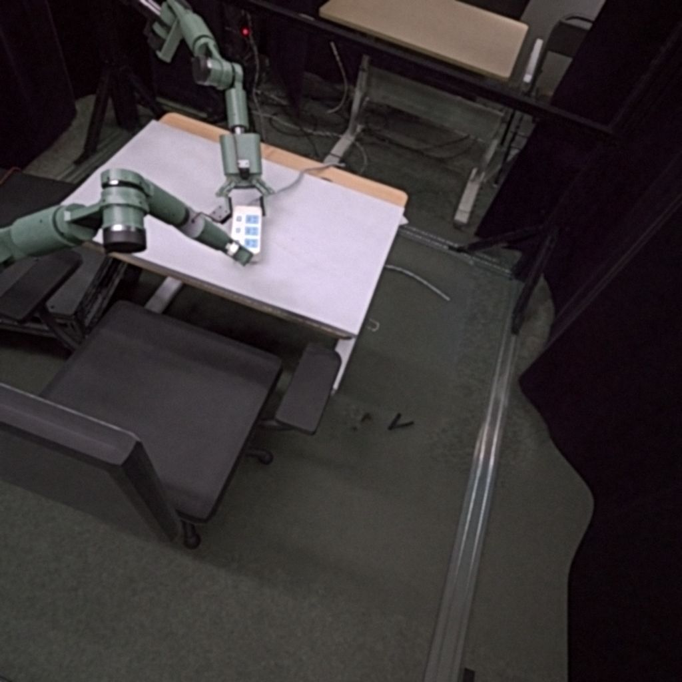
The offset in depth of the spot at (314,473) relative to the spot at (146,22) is -2.2 ft.
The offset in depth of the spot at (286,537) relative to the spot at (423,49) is -1.4 ft.
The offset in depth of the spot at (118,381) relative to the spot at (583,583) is -0.8 ft.
